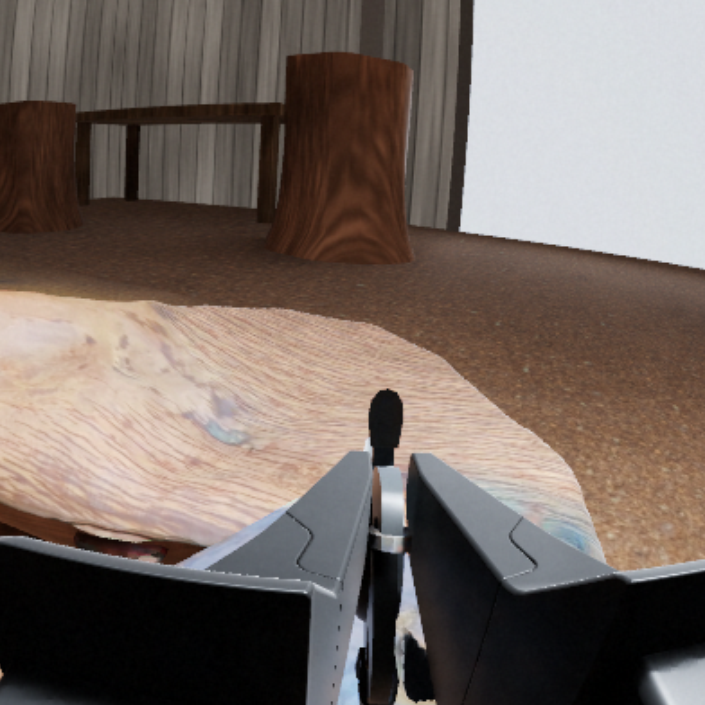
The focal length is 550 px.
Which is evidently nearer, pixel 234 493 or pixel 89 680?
pixel 89 680

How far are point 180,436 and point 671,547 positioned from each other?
1.801 feet

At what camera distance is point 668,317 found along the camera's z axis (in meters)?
1.632

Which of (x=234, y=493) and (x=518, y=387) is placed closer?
(x=234, y=493)

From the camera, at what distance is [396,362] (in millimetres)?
651

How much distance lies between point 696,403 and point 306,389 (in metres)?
0.836

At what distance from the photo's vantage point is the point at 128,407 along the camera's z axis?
426mm

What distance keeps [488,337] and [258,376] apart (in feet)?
2.764

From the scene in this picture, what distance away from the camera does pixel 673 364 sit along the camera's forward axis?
1.185m

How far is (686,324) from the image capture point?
61.37 inches

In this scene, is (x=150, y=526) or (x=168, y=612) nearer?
(x=168, y=612)

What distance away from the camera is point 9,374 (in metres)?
0.398

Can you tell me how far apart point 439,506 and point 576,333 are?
1.421 metres

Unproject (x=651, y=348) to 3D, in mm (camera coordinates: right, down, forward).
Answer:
(779, 4, 1299)

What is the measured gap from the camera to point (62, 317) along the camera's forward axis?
46.6cm

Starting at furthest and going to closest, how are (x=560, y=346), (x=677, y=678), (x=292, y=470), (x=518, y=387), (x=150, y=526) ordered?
(x=560, y=346)
(x=518, y=387)
(x=292, y=470)
(x=150, y=526)
(x=677, y=678)

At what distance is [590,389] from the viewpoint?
1016mm

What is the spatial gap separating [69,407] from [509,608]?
41.1cm

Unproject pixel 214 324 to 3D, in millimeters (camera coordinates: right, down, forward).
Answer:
(-159, -31, 625)

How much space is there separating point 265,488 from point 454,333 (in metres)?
0.983

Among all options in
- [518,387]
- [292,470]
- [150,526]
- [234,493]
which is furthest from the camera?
[518,387]

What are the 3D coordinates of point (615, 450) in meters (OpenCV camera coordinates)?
(0.400, 0.155, 0.772)

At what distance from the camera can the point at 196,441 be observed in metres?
0.439
